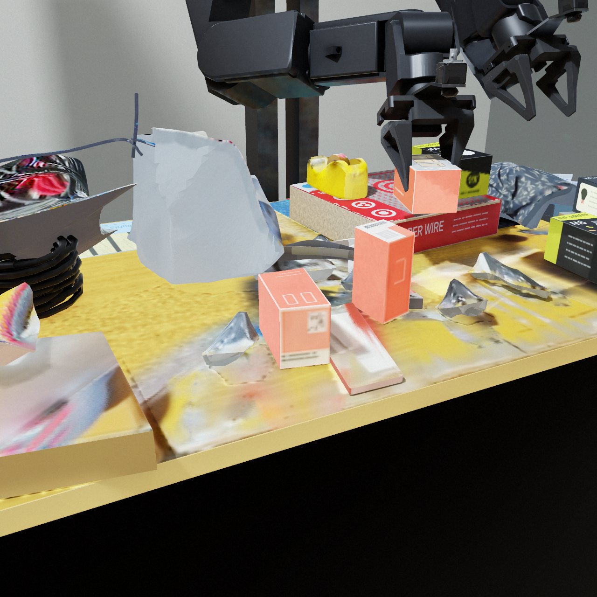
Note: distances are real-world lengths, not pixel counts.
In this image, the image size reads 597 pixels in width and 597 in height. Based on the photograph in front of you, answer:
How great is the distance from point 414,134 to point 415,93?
66 millimetres

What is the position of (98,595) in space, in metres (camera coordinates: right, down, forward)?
(-0.158, 0.235, 0.499)

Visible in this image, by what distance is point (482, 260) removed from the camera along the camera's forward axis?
0.760m

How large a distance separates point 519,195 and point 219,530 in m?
0.683

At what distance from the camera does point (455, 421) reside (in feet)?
1.998

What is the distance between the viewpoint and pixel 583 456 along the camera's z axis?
73.1 centimetres

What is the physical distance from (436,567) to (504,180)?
588 millimetres

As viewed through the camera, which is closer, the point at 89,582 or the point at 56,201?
the point at 89,582

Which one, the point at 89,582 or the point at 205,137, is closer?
the point at 89,582

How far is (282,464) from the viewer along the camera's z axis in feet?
1.745

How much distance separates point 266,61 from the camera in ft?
2.746

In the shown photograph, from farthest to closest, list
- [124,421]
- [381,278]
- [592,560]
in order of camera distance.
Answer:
1. [592,560]
2. [381,278]
3. [124,421]

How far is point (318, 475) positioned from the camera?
21.87 inches

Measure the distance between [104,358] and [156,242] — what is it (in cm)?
24.2

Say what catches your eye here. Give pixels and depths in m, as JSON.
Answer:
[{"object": "upright orange box", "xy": [388, 274], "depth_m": 0.635}, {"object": "yellow tape dispenser", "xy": [336, 177], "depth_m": 0.882}]

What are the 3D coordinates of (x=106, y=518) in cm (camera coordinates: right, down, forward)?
(-14.5, 16.6, 47.5)

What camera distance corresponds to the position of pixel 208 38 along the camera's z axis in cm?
89.3

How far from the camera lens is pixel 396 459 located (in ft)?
1.942
